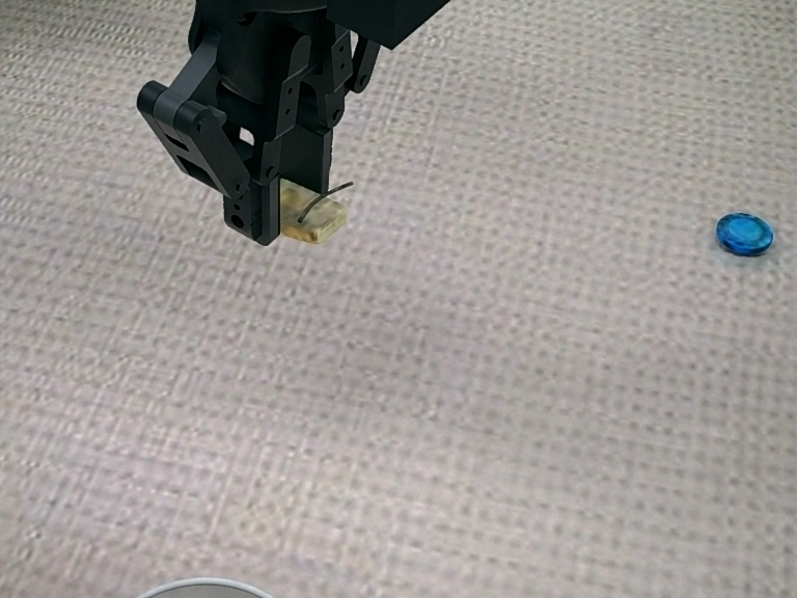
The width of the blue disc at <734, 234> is 1.2 inches.
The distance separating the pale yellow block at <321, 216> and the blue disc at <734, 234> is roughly 10.5 inches.
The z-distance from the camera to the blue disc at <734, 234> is 30.4 inches.
